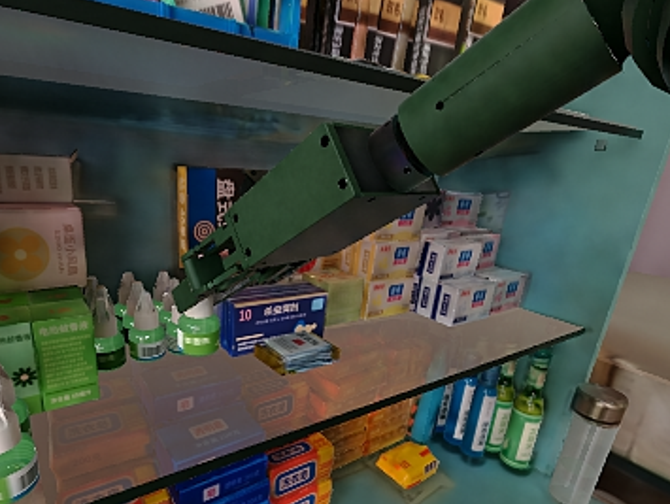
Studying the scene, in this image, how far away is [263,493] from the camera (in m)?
0.458

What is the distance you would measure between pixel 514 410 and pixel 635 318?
1.970 ft

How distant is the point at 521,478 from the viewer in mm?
726

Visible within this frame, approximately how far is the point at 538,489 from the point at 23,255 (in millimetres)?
828

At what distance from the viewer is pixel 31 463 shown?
8.68 inches

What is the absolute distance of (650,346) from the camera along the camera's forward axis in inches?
38.03

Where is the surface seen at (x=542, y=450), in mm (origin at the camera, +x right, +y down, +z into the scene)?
(349, 356, 751)

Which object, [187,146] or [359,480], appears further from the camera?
[359,480]

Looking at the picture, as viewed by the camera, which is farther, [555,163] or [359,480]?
[555,163]

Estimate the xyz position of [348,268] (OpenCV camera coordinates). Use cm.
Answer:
(1.0, 3.3, 65.0)

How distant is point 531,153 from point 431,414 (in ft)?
1.573

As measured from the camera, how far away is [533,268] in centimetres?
76.1

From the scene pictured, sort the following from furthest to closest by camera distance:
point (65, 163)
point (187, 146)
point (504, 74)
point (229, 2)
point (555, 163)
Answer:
1. point (555, 163)
2. point (187, 146)
3. point (65, 163)
4. point (229, 2)
5. point (504, 74)

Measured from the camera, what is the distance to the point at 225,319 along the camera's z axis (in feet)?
1.502

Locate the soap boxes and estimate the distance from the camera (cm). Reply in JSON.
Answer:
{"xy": [378, 263], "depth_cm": 60.9}

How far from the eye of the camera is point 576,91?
18.5 cm

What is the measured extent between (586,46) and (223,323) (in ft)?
1.305

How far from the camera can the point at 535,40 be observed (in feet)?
0.578
